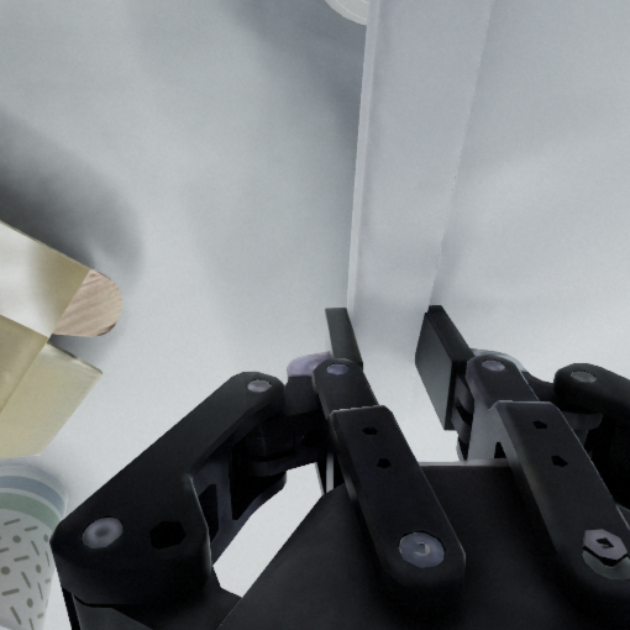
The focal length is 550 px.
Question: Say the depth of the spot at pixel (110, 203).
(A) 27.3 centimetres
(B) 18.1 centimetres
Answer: A

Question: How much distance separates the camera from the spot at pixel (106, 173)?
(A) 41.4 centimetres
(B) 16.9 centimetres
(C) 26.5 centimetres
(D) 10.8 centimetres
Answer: C

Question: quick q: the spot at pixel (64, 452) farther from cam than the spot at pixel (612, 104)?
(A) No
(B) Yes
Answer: B

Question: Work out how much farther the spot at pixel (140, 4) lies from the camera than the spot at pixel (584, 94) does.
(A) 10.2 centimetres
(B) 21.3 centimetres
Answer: A

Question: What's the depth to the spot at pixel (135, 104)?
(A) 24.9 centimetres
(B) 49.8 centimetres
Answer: A

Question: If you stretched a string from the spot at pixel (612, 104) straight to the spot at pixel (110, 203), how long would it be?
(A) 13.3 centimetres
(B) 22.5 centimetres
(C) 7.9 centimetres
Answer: B

